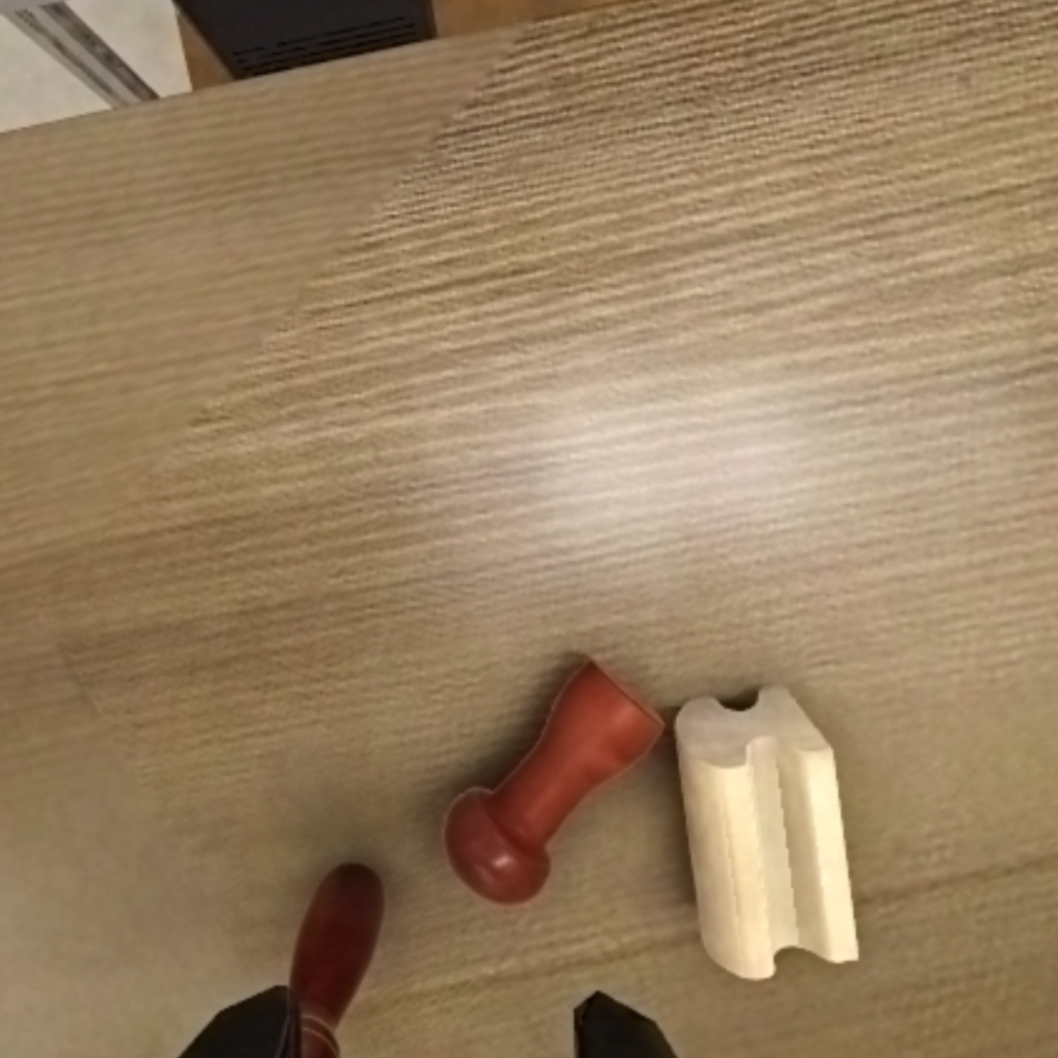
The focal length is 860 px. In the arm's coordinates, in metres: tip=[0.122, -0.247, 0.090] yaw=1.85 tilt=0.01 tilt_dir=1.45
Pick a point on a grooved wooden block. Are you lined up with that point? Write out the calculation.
Grooved wooden block: pixel (782, 884)
Spot straight below the gripper: (460, 844)
Offset right in the image ≈ 0.072 m
Offset up in the image ≈ -0.009 m
Image right, in the arm's axes = (cos(yaw), sin(yaw)) = (cos(1.85), sin(1.85)) = (-0.276, 0.961)
Image up, in the arm's axes = (-sin(yaw), cos(yaw)) = (-0.961, -0.276)
Move = offset right * image right + offset up * image up = 0.072 * (-0.276, 0.961) + (-0.009) * (-0.961, -0.276) = (-0.011, 0.072) m
Target = tip + move = (0.122, -0.247) + (-0.011, 0.072) = (0.111, -0.175) m
Length of the move = sqrt((-0.011)^2 + 0.072^2) = 0.073 m
Lined up (within 0.02 m)? 0.073 >= 0.02, so no
